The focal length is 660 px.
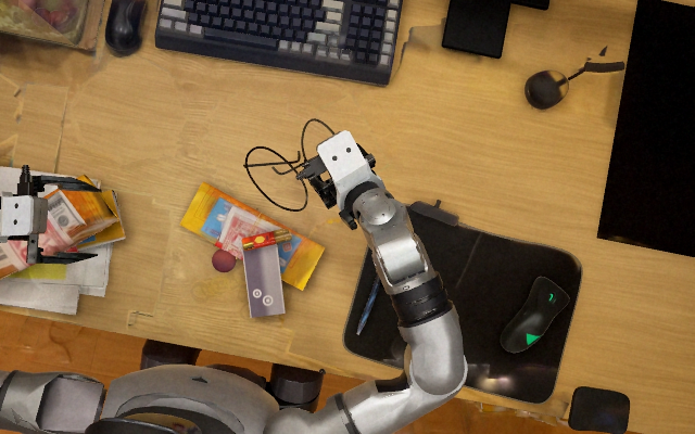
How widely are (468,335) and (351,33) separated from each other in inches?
20.72

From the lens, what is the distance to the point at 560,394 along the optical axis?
1.07m

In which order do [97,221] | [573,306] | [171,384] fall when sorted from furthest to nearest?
[573,306], [97,221], [171,384]

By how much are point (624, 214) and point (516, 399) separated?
35.5 cm

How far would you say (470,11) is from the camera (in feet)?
3.56

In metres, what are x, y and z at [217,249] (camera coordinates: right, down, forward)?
(-0.210, 0.052, 1.061)

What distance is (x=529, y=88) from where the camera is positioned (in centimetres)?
107.6

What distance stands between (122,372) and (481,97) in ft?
4.16

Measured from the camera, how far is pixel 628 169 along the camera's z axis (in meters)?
1.09

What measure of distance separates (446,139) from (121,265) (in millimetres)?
568

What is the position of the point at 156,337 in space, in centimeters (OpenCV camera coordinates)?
(-30.5, 19.4, 105.0)

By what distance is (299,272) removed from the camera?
104.4cm

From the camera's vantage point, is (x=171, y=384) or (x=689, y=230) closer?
(x=171, y=384)

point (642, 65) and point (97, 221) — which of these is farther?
point (642, 65)

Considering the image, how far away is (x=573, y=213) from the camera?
1.09m

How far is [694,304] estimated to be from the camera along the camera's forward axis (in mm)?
1088

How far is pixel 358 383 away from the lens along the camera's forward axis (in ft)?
5.99
